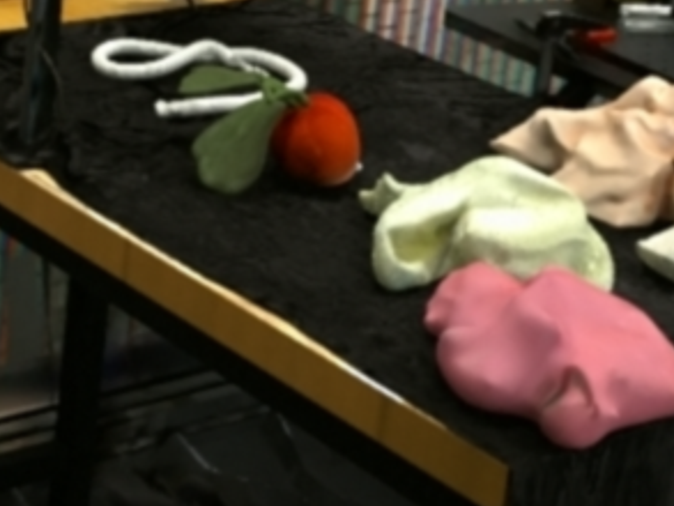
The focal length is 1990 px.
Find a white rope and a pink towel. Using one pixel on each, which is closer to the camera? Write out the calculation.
White rope: pixel (240, 58), depth: about 197.8 cm
Pink towel: pixel (507, 334), depth: about 130.7 cm
Comparison: 130.7 < 197.8
Answer: pink towel
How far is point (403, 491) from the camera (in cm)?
137.0
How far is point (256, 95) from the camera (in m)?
1.873
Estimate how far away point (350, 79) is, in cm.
198.4
